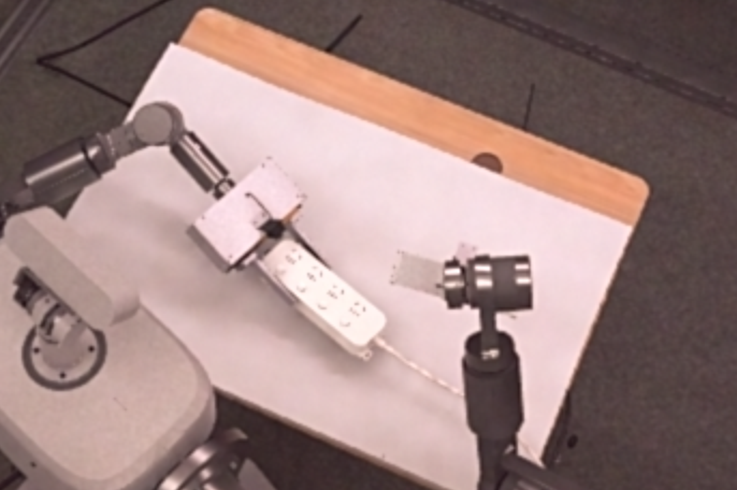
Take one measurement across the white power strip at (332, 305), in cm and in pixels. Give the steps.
True size ≈ 22.3 cm
Edges: (266, 251), (382, 346)
Size in pixels = √((382 − 266)² + (346 − 251)²) = 150 px
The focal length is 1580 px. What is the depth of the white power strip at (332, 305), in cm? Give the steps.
Depth = focal length × true size / size in pixels = 1580 × 22.3 / 150 = 234.9 cm
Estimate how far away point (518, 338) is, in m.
2.356
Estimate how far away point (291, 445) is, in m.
2.937
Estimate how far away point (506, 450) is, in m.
1.985
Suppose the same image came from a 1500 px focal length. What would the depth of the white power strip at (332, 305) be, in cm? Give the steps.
Depth = focal length × true size / size in pixels = 1500 × 22.3 / 150 = 223.0 cm
